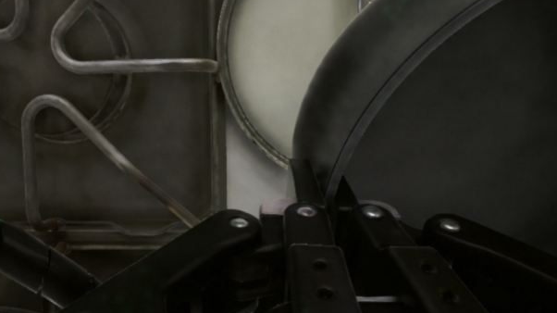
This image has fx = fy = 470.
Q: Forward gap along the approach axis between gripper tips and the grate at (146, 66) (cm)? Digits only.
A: 11.0
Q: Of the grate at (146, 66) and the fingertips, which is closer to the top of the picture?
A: the grate at (146, 66)
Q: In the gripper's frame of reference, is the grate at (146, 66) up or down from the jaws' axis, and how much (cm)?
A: 2.0 up
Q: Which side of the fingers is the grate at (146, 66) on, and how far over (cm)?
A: 7.4 to the left
